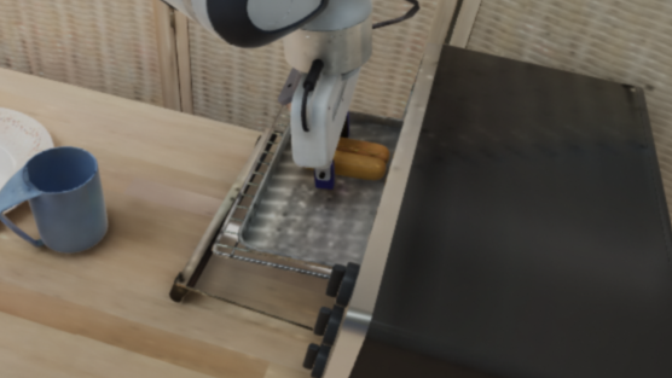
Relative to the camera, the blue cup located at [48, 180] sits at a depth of 707 millimetres.
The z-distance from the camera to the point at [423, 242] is 487 millimetres.
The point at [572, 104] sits 652 millimetres from the camera.
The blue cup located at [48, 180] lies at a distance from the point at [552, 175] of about 551 millimetres.
